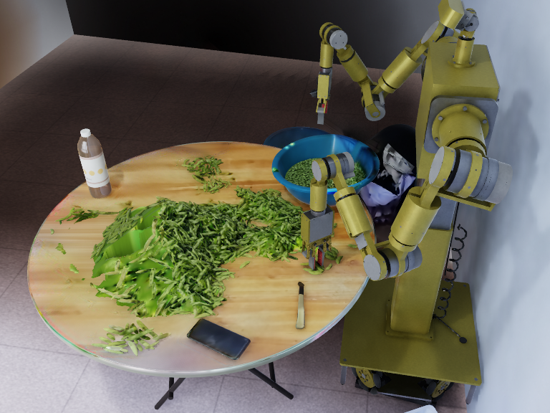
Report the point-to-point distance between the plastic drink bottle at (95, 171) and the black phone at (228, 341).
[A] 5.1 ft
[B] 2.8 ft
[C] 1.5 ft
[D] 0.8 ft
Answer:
[B] 2.8 ft
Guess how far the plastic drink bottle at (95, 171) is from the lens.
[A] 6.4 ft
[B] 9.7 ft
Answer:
[A] 6.4 ft
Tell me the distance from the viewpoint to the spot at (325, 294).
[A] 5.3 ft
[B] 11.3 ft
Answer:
[A] 5.3 ft
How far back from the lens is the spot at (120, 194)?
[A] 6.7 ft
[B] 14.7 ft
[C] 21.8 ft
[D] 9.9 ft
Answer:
[A] 6.7 ft
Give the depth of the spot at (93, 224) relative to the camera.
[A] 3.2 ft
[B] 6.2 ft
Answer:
[B] 6.2 ft
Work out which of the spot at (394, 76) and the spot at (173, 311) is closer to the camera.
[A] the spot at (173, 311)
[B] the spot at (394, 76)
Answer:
[A] the spot at (173, 311)
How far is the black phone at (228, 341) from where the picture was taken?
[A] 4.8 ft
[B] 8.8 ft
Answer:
[A] 4.8 ft
